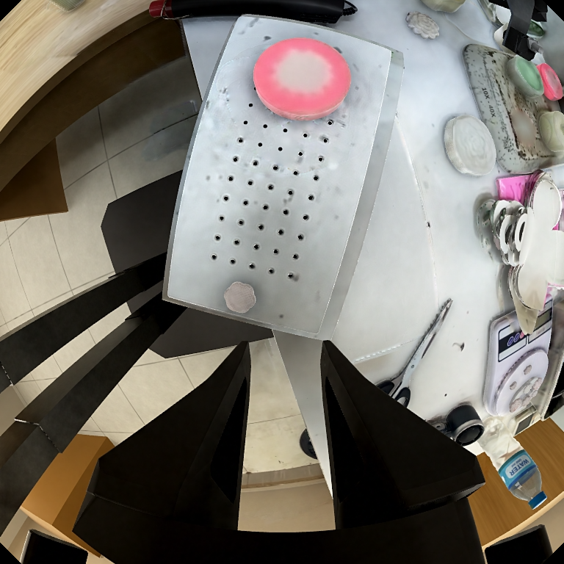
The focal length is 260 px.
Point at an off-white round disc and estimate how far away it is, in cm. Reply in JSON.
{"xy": [465, 144], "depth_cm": 21.6}
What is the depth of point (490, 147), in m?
0.214
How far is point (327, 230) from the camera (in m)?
0.125
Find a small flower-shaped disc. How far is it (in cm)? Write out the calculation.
Position in the image: (239, 291)
Endpoints: (224, 297), (255, 297)
Span in the image = 255 − 224 = 31 px
Actual span ≈ 1.6 cm
Depth = focal length × actual span ÷ span in the image = 260 × 1.6 ÷ 31 = 13.4 cm
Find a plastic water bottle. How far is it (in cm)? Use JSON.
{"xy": [497, 436], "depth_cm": 30.2}
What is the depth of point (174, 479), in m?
0.034
